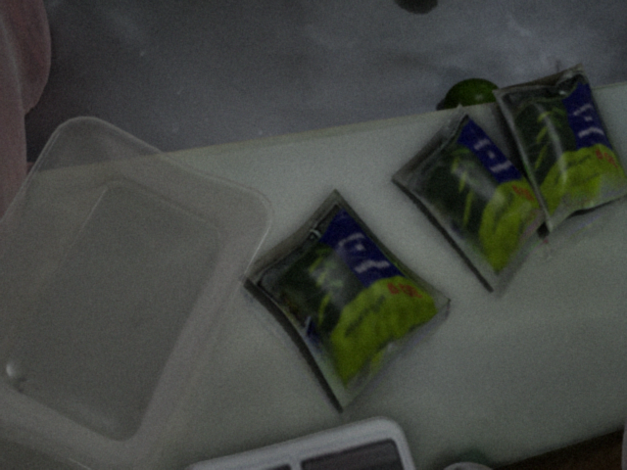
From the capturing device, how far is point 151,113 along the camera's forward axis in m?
0.657

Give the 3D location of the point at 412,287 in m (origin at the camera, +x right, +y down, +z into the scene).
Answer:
(0.074, 0.039, 0.541)

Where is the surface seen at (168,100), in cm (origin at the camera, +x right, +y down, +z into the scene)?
(-13.4, -12.4, 66.3)

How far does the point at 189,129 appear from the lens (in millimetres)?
660

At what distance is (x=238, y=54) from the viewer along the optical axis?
69.1 centimetres

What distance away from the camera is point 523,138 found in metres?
0.594

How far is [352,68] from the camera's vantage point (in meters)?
0.711

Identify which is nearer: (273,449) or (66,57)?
(273,449)

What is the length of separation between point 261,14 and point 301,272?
12.32 inches

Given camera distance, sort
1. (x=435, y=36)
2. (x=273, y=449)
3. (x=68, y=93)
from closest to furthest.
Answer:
(x=273, y=449), (x=68, y=93), (x=435, y=36)

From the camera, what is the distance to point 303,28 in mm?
713

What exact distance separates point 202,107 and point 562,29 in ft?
1.309

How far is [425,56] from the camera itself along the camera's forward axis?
0.732 m

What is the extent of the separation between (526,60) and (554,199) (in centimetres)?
23.6

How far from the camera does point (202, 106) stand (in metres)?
0.669

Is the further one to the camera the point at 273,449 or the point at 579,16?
the point at 579,16

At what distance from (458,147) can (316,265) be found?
0.156 meters
